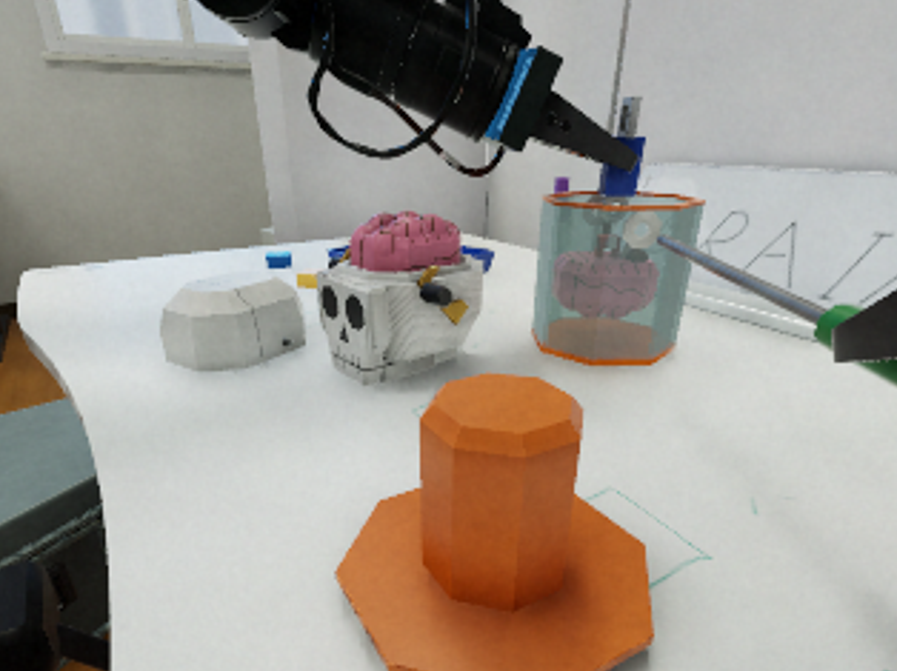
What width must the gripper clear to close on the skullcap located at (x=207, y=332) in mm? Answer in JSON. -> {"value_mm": 99}
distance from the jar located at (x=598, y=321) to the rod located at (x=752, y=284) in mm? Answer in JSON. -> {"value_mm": 137}
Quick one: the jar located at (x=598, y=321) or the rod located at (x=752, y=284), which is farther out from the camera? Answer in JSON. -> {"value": "jar"}
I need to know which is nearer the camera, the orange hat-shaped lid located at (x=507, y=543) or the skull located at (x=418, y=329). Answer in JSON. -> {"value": "orange hat-shaped lid"}
